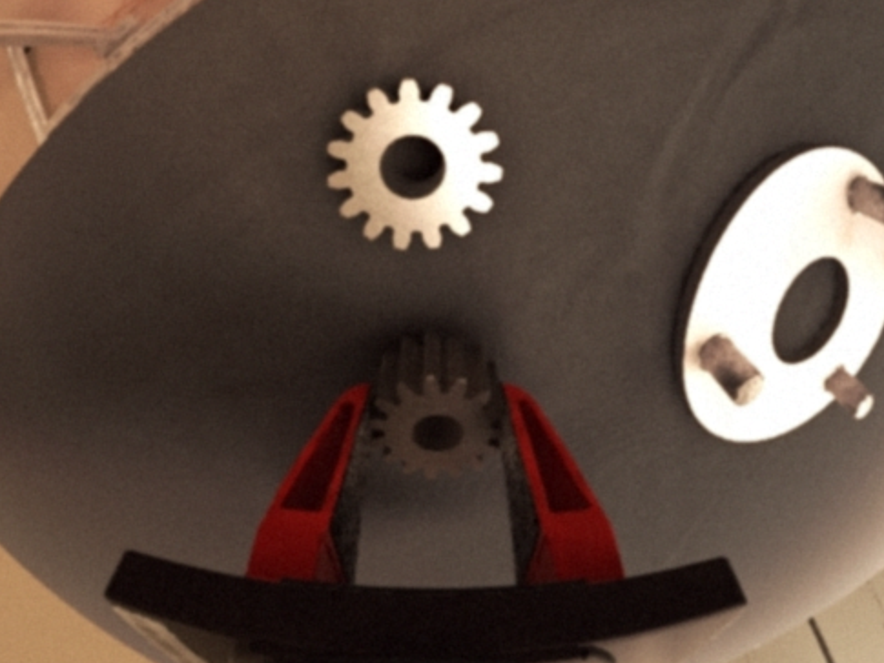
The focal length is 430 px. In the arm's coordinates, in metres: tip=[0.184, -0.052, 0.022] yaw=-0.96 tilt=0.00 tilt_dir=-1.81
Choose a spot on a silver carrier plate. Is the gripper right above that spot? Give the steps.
Silver carrier plate: pixel (775, 234)
Spot straight below the gripper: (435, 357)
Error right in the picture ≈ 0.120 m
Error up in the picture ≈ 0.053 m
Picture right, in the arm's axes = (cos(yaw), sin(yaw)) = (cos(-0.96), sin(-0.96)) = (0.574, -0.819)
Picture up, in the arm's axes = (-sin(yaw), cos(yaw)) = (0.819, 0.574)
Move = error right * picture right + error up * picture up = 0.120 * (0.574, -0.819) + 0.053 * (0.819, 0.574) = (0.112, -0.068) m
New position = tip + move = (0.184, -0.052) + (0.112, -0.068) = (0.296, -0.120) m
Length of the move = sqrt(0.112^2 + (-0.068)^2) = 0.131 m
Lined up (within 0.02 m)? 0.131 >= 0.02, so no
